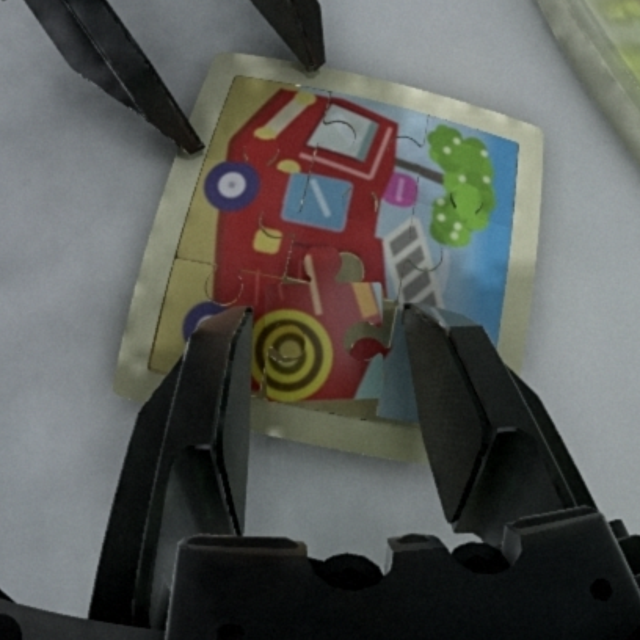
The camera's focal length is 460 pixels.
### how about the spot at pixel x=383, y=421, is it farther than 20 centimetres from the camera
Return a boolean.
False

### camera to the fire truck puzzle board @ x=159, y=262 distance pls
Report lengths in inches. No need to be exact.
5 inches, roughly.

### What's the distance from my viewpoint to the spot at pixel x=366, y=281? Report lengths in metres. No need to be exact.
It's 0.12 metres away.

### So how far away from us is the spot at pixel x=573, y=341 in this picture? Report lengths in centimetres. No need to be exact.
Depth: 12 centimetres.

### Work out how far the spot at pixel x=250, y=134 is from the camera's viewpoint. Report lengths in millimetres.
122 millimetres or so.

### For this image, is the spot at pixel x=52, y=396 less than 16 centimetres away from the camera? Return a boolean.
True

